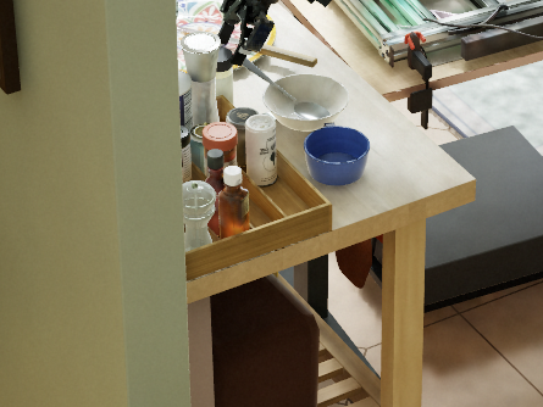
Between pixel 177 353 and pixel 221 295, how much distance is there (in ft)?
1.40

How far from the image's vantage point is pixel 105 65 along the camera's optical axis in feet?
10.52

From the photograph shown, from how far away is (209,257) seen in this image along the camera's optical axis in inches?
138.70

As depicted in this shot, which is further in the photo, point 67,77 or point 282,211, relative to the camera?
point 282,211

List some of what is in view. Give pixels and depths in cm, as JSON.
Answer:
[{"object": "wooden spice tray", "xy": [289, 219], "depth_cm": 356.7}, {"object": "bottle", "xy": [227, 204], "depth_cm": 351.5}, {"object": "white shaker", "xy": [261, 160], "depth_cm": 367.7}, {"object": "blue bowl", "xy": [348, 151], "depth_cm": 378.9}, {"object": "spoon", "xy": [306, 110], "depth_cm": 386.7}]

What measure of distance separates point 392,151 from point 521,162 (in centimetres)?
128.8

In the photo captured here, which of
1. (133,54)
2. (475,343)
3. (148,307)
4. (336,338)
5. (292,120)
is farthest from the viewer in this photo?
(475,343)

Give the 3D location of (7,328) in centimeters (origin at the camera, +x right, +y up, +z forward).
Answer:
(-46.0, -21.8, 401.5)

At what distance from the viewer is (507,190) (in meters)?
4.96

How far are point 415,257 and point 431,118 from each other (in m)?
1.70

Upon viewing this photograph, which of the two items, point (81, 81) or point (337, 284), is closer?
point (81, 81)

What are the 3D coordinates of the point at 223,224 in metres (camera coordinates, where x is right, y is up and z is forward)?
(-0.073, -0.033, 3.543)

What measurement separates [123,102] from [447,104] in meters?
2.39

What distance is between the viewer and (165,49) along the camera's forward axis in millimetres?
3232

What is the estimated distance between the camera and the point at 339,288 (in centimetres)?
500.4

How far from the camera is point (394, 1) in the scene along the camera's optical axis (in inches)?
166.15

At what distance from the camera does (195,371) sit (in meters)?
3.73

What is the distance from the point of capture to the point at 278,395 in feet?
13.01
